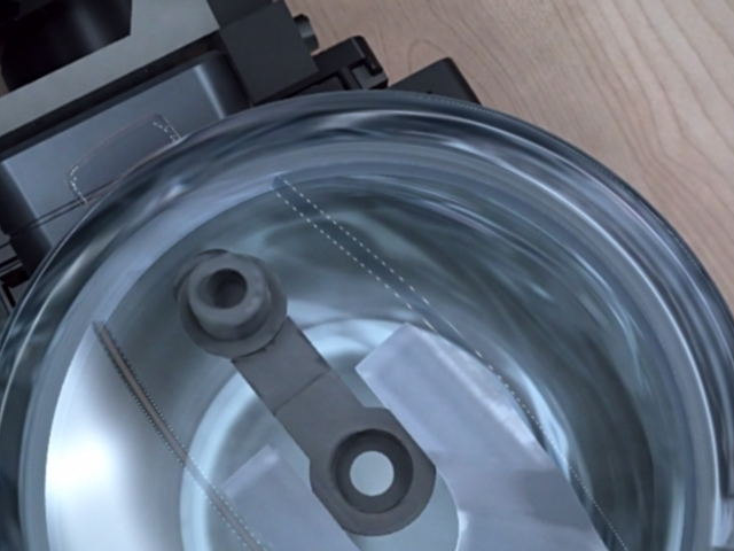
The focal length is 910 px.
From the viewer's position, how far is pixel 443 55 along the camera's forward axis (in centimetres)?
29.6

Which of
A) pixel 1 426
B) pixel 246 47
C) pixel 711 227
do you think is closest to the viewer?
pixel 1 426

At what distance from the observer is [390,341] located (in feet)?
0.353

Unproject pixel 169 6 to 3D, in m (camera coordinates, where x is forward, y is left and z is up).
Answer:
(0.141, 0.031, 0.042)

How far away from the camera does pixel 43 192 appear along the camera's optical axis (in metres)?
0.130

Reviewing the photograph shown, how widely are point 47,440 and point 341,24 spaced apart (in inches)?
8.72

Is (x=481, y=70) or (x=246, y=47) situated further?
(x=481, y=70)

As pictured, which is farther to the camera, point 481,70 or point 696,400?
point 481,70

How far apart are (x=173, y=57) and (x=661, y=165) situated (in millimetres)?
181

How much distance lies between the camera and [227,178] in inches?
4.31

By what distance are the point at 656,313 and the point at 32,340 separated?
7.1cm

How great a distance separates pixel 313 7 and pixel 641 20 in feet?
0.354

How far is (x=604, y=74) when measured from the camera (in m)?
0.294

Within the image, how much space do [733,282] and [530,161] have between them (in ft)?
0.625

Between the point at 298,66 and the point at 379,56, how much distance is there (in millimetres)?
161

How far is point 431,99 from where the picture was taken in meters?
0.108

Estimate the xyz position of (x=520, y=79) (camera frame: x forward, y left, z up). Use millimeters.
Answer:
(293, -49, 63)

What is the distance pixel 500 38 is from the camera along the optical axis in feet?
0.976

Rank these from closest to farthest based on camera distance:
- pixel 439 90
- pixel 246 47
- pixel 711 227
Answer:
1. pixel 246 47
2. pixel 439 90
3. pixel 711 227

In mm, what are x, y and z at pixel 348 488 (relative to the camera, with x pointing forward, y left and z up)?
(107, 2, -25)

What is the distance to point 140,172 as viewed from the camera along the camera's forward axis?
0.343ft

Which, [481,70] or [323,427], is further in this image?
[481,70]

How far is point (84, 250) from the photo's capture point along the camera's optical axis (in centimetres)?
10.3
